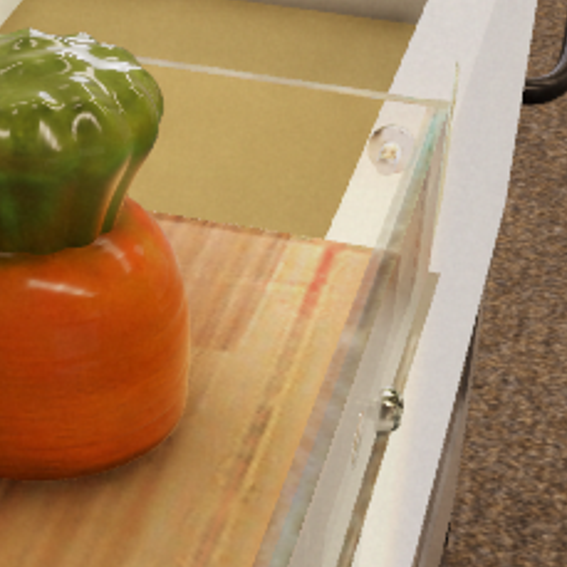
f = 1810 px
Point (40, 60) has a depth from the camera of 19.9 cm.
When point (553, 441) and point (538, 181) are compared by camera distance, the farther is point (538, 181).
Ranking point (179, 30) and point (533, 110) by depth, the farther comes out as point (533, 110).
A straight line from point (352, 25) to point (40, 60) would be 39.5 cm long.
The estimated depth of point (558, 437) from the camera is 118.0 cm.
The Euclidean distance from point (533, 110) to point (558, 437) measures 52.1 cm.
